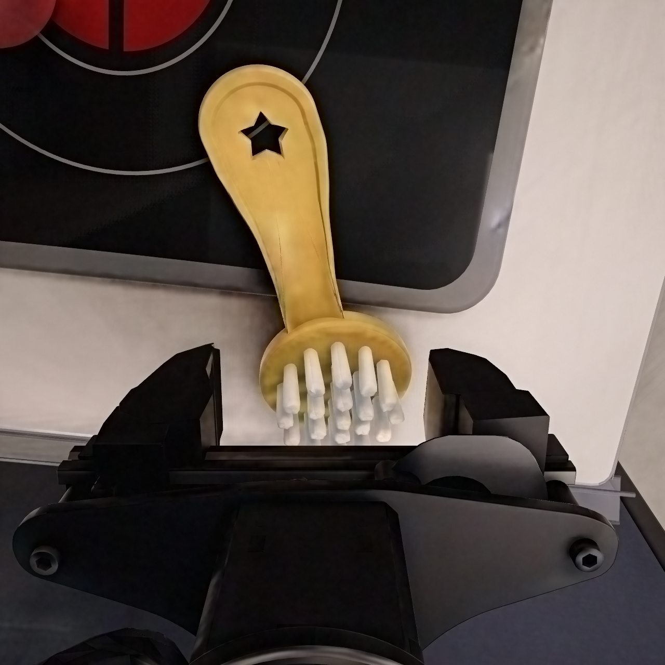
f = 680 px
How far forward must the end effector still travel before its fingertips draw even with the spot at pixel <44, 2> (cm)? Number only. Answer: 0.6
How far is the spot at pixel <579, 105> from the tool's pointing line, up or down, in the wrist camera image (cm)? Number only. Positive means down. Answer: -7.1
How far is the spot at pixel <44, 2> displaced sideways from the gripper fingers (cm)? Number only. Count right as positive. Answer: -6.3
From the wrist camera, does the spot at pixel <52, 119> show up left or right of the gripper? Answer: left
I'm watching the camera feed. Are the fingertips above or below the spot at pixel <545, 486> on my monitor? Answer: Above.
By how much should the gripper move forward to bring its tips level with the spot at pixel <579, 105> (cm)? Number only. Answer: 1.8
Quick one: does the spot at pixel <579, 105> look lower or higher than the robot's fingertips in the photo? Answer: Higher.
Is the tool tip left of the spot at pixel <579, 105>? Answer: Yes.
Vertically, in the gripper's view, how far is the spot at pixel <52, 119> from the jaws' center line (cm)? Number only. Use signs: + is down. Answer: -6.8
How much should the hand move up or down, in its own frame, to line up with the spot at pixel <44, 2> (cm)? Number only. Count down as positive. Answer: -9.3
